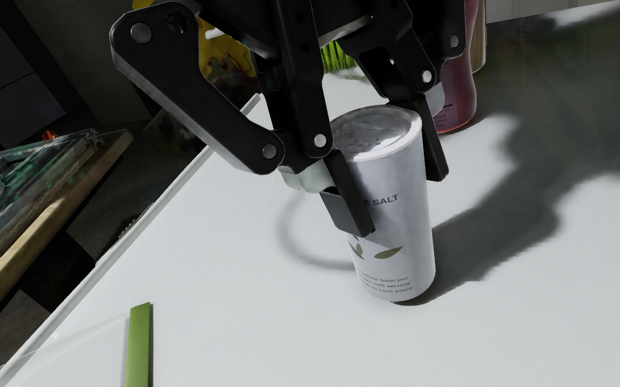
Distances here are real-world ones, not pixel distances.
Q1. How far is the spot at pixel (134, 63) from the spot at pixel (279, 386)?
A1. Approximately 6.0 in

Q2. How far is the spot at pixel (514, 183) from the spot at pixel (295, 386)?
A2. Approximately 7.0 in

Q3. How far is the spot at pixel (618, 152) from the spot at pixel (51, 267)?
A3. Approximately 28.5 in

